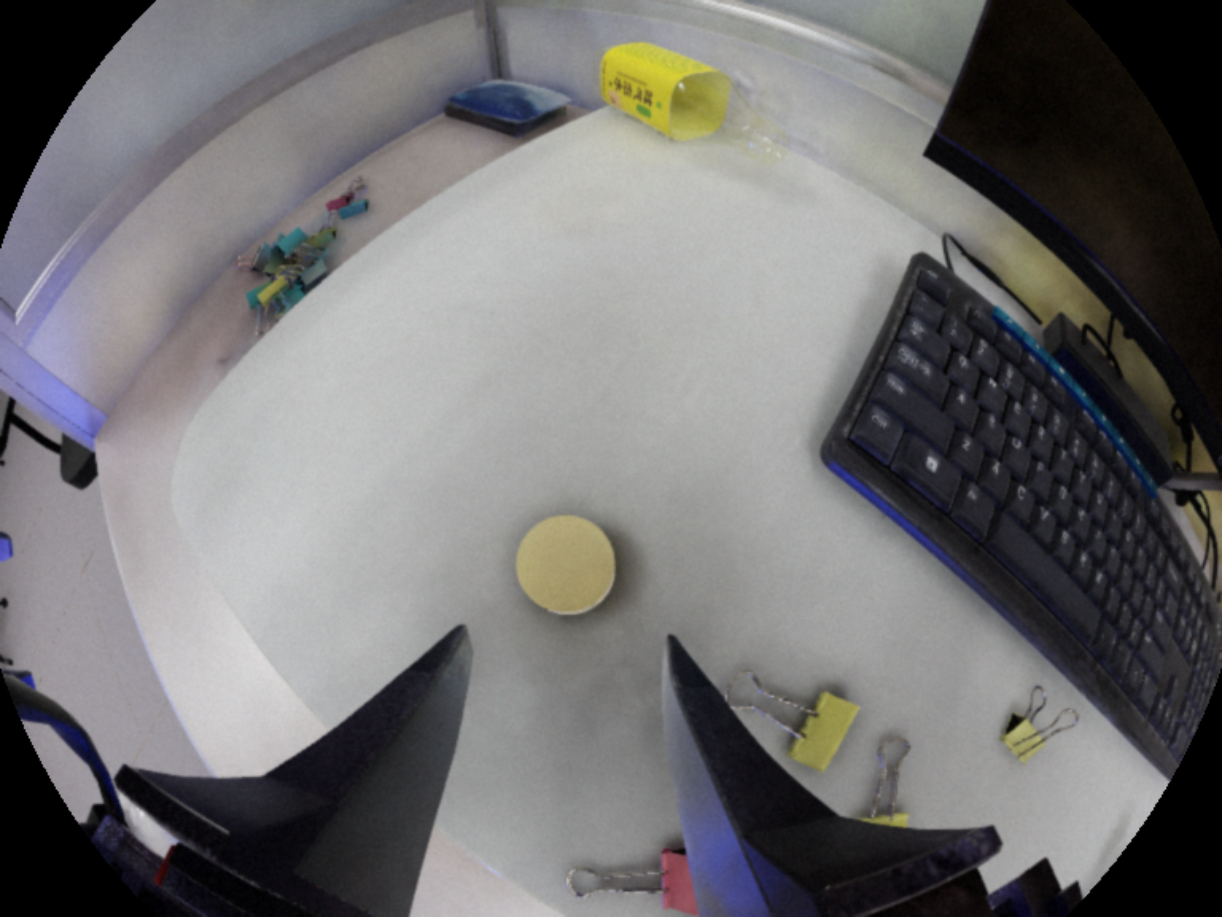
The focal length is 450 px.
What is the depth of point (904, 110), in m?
0.20
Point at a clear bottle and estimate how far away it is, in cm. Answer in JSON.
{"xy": [718, 102], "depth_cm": 21.3}
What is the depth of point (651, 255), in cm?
21.0
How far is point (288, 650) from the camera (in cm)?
13.4
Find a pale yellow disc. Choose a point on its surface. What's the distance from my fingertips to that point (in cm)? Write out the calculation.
Where the fingertips would meet: at (560, 652), depth ≈ 10.1 cm
Pale yellow disc: at (572, 583), depth ≈ 13.6 cm
Ahead = object depth - fingertip depth = 13.6 - 10.1 = 3.5 cm
Right of the fingertips ≈ 0.0 cm
Down from the fingertips ≈ -0.8 cm
Distance = √(ahead² + right² + down²) = √(3.5² + 0.0² + (-0.8)²) = 3.6 cm
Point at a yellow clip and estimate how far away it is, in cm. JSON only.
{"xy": [821, 741], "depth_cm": 11.8}
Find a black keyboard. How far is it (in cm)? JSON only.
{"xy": [1028, 479], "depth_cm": 13.7}
